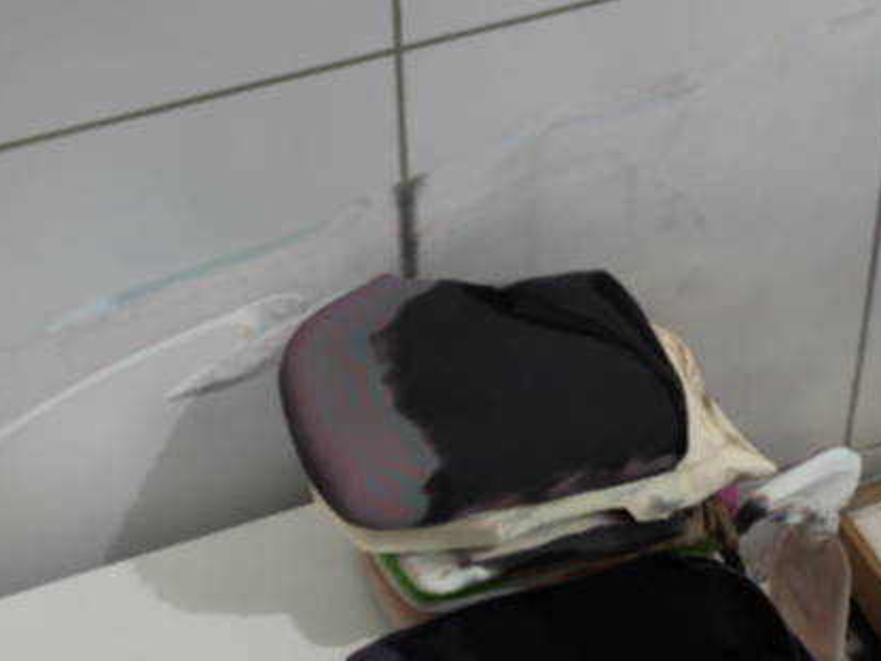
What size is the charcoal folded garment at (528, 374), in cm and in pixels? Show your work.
Actual span ≈ 23.0 cm
Edge pixels: (288, 425), (662, 346)
Apparent span = √((662 - 288)² + (425 - 346)²) = 382 px
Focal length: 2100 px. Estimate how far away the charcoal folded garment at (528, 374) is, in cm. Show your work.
Depth = focal length × actual span / apparent span = 2100 × 23.0 / 382 = 126.4 cm
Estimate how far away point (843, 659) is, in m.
1.49
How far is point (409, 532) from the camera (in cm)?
120.0
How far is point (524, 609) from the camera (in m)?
1.22
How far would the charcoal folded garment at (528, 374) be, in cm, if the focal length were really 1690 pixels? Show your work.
Depth = focal length × actual span / apparent span = 1690 × 23.0 / 382 = 101.8 cm
